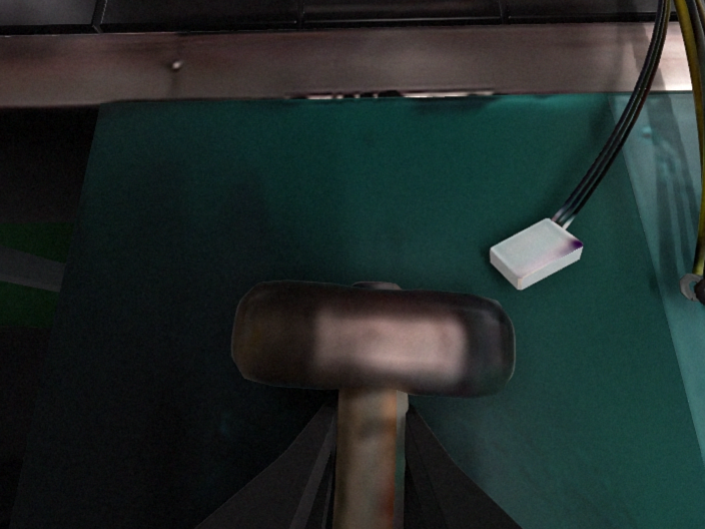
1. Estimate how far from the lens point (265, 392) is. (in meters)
roughly 0.115 m
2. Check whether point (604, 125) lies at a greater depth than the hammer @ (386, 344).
yes
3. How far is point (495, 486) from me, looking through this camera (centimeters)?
roughly 10.3 cm
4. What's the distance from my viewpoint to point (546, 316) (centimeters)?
roughly 11.7 cm
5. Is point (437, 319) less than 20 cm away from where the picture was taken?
yes
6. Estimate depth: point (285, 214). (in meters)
roughly 0.133 m
